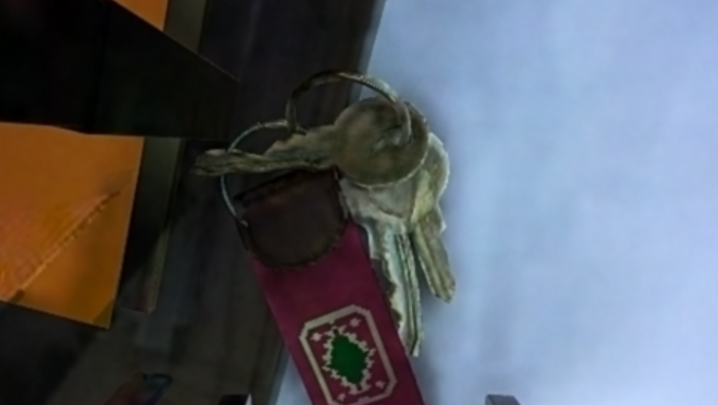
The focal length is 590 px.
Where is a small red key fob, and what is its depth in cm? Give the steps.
Location: (361, 337)
Endpoints: (271, 311), (444, 222)
Size in the image = √((444 - 271)² + (311 - 222)²) = 195 px
True size ≈ 5.1 cm
Depth = focal length × true size / size in the image = 590 × 5.1 / 195 = 15.4 cm
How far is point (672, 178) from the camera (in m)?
0.157
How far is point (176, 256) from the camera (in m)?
0.901
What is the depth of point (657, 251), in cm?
16.1
